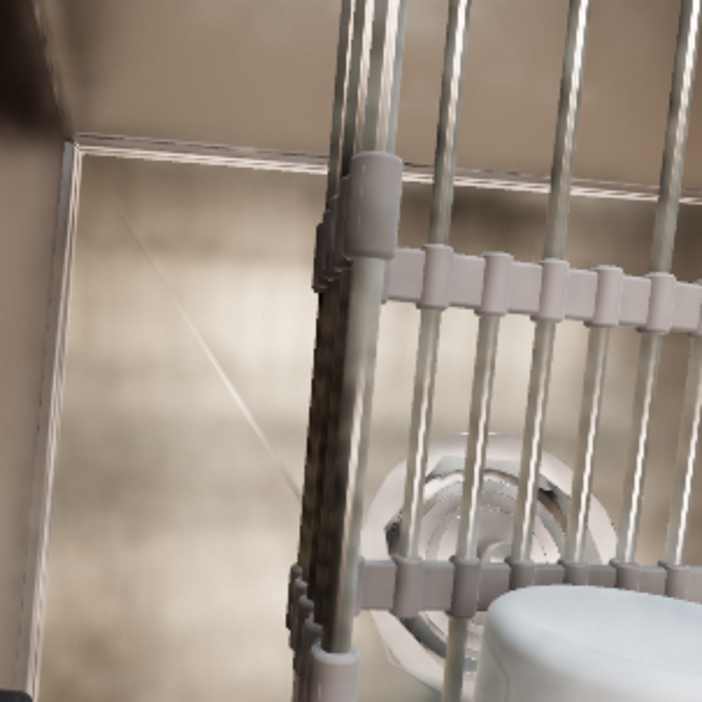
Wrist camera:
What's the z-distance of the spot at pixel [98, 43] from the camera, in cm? 25.6 centimeters
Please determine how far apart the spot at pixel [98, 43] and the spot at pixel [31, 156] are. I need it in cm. 5.5 centimeters
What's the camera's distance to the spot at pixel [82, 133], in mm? 290 millimeters
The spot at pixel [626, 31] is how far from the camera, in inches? 10.9 inches
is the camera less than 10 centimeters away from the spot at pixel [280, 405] No
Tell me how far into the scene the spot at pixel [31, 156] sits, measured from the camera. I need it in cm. 23.3 centimeters
